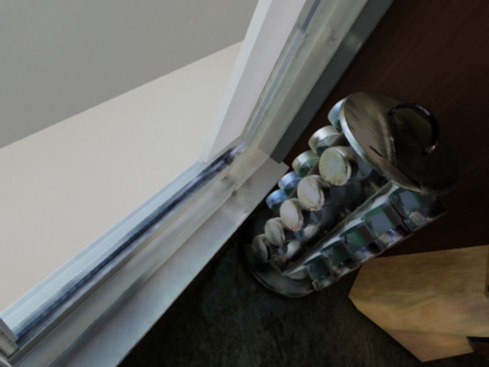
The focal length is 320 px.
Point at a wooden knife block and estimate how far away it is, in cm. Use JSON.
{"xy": [431, 326], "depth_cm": 53.1}
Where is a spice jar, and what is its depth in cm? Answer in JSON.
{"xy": [320, 197], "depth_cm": 39.5}
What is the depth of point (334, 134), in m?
0.474
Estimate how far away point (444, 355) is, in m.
0.553
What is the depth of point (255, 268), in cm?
57.0
